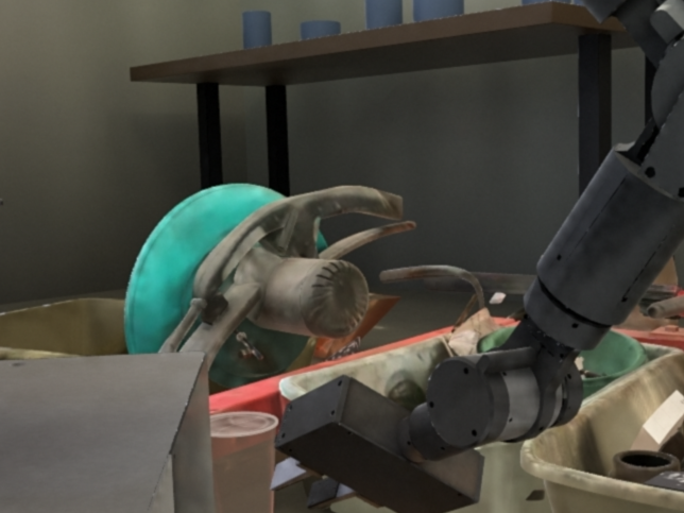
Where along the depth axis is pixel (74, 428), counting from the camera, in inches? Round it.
23

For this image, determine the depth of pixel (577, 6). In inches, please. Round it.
88

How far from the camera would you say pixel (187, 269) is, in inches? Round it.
60

